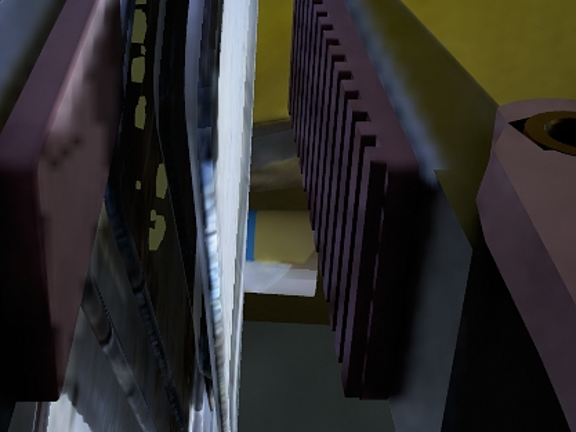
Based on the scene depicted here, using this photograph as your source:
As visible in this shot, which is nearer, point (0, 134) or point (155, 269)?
point (0, 134)

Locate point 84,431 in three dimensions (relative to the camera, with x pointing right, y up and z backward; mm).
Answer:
(-55, -58, -239)

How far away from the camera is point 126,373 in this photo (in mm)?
205

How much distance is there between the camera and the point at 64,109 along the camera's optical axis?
0.06 m

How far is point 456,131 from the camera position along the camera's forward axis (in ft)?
0.19

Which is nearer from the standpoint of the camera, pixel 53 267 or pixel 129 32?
pixel 53 267

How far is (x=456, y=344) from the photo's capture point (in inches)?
1.88

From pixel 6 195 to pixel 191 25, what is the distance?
0.06m

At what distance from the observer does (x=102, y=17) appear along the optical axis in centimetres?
8.8

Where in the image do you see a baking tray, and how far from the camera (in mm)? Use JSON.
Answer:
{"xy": [216, 184], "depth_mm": 108}

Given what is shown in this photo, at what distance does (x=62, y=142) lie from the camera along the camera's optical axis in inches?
2.51

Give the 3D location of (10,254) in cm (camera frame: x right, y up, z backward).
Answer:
(-1.8, -0.2, -5.7)

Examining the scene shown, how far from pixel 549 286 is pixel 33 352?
3.8cm

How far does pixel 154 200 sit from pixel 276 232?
116.1cm

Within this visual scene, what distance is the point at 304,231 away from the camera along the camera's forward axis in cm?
139.4

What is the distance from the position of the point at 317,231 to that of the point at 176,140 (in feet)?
0.47

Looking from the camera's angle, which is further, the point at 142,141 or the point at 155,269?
the point at 155,269

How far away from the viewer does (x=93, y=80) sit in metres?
0.08
